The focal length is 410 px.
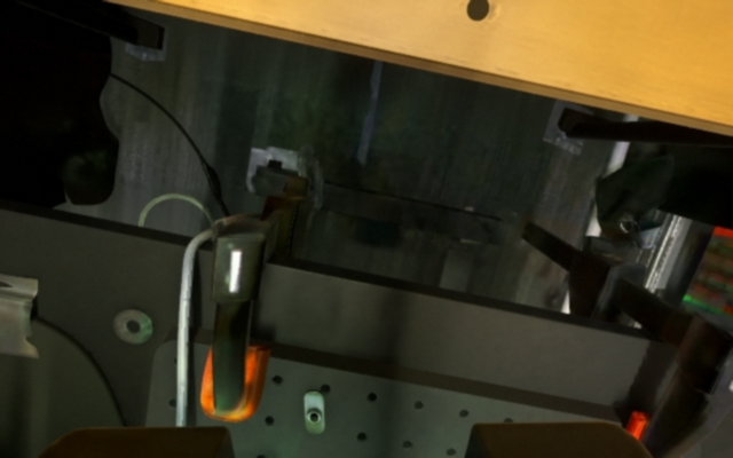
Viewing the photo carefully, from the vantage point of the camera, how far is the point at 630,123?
80.0 cm

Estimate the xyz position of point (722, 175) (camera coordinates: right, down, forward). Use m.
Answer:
(0.753, -0.113, 0.871)

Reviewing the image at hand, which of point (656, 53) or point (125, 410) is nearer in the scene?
point (656, 53)

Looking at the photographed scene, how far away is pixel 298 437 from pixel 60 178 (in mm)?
1084

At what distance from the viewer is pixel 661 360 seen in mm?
232

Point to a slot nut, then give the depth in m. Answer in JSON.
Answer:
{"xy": [315, 404], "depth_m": 0.216}

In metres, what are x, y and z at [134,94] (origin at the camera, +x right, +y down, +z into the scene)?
(-0.556, -0.323, 0.986)

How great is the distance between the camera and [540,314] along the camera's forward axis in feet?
0.755

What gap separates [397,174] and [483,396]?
2.820ft

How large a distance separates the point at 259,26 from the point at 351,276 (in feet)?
0.417

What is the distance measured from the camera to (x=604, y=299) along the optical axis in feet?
0.896

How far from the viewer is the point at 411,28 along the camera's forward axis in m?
0.174

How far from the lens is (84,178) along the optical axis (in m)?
1.018

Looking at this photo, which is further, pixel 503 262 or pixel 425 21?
pixel 503 262

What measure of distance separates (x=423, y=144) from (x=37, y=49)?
0.831 m

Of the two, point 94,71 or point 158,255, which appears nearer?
point 158,255

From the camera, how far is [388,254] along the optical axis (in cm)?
110.0

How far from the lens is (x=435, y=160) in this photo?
41.07 inches

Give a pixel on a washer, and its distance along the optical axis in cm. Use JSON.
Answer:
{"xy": [146, 324], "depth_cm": 21.6}
